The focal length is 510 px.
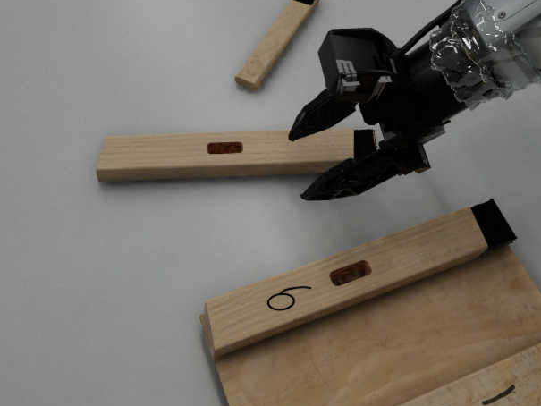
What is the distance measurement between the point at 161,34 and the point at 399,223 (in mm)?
299

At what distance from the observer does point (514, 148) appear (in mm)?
455

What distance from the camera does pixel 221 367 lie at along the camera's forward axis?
33.8cm

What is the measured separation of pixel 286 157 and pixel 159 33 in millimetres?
203

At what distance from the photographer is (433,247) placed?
36.3 cm

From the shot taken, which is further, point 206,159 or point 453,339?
point 206,159

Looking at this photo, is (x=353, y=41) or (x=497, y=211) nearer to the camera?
(x=353, y=41)

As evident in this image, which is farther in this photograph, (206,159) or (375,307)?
(206,159)

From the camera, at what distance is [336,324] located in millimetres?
354

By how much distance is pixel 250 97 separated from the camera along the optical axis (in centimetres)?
47.6

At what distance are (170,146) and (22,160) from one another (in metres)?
0.130

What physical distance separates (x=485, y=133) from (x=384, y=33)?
0.480ft

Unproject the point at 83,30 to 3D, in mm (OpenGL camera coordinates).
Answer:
(-187, 172, -512)

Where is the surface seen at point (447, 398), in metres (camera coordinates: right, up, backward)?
(0.110, -0.121, -0.314)

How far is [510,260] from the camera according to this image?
380 millimetres

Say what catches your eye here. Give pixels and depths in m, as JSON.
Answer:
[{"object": "short wooden crossbar", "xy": [300, 10], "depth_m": 0.517}, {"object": "long wooden block", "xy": [232, 155], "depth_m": 0.421}]

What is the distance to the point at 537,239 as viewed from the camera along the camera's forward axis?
41.2cm

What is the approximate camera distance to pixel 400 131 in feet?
1.006
